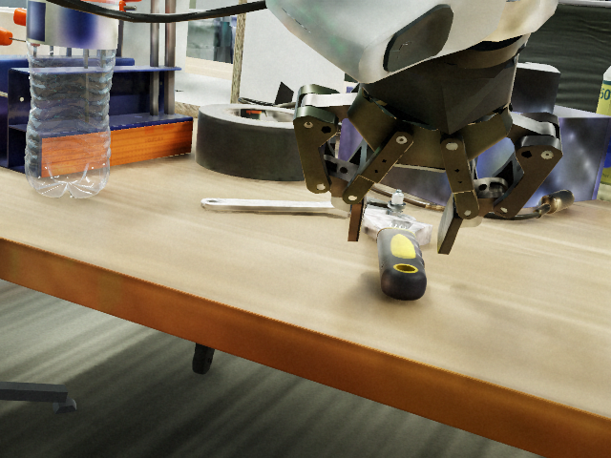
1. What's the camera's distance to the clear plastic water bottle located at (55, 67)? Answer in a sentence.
The camera is 53.9 centimeters from the clear plastic water bottle located at (55, 67).
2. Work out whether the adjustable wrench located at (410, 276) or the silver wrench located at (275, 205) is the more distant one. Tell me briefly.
the silver wrench
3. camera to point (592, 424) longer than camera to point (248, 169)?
No
